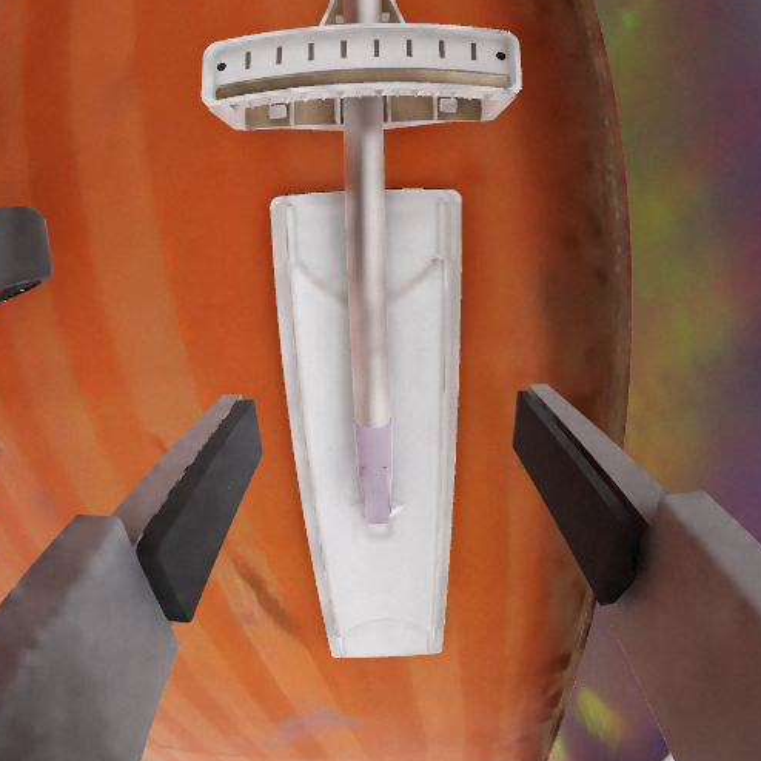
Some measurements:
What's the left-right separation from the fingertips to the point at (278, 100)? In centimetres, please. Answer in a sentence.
Lining my fingers up with the point at (278, 100) takes a sideways move of 4.7 cm to the left.
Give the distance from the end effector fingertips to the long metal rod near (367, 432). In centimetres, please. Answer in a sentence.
Distance from the claw tips to the long metal rod near (367, 432) is estimated at 17.9 cm.
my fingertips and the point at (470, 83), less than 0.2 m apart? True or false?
True.
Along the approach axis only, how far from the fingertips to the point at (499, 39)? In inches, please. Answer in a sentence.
Only counting the approach direction, the point at (499, 39) is forward of the fingertip plane by 5.0 in.
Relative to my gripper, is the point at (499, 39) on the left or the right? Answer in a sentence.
Compared with the jaws, the point at (499, 39) is off to the right.
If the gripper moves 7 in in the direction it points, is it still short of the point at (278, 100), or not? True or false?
False.
